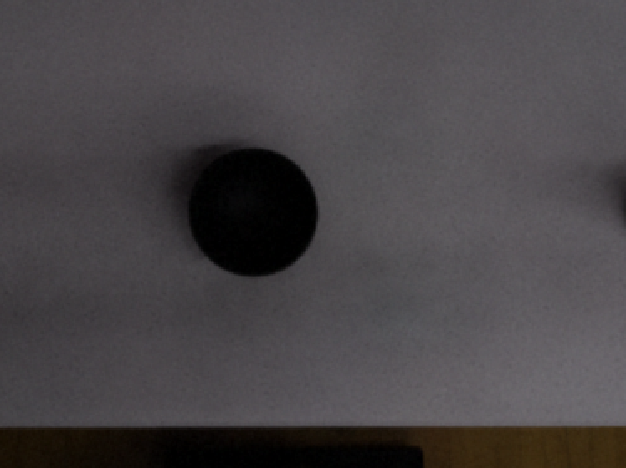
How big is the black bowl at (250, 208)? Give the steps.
Actual size ≈ 12.2 cm
Edge pixels: (253, 148), (253, 277)
Apparent size = 277 - 148 = 129 px
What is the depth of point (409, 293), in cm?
57.4
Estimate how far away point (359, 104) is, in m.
0.609
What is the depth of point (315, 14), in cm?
62.7
